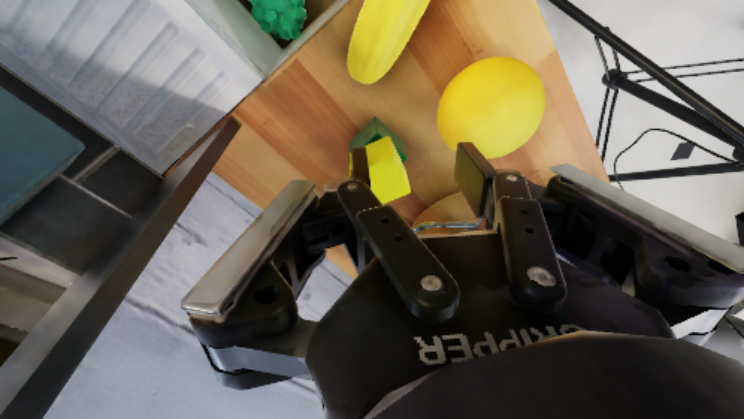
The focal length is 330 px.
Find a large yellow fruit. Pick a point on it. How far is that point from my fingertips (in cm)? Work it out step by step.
Where the fingertips would meet: at (411, 157), depth ~ 17.0 cm
Large yellow fruit: at (504, 99), depth ~ 18.0 cm
Forward = object depth - fingertip depth = 18.0 - 17.0 = 1.0 cm
Right of the fingertips ~ 5.2 cm
Down from the fingertips ~ -3.3 cm
Distance = sqrt(forward**2 + right**2 + down**2) = sqrt(1.0**2 + 5.2**2 + (-3.3)**2) = 6.2 cm
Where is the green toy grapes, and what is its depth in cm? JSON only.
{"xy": [278, 17], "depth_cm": 25.2}
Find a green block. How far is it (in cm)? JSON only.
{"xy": [372, 135], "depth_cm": 21.7}
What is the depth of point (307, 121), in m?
0.24
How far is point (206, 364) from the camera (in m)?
0.18
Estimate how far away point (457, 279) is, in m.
0.09
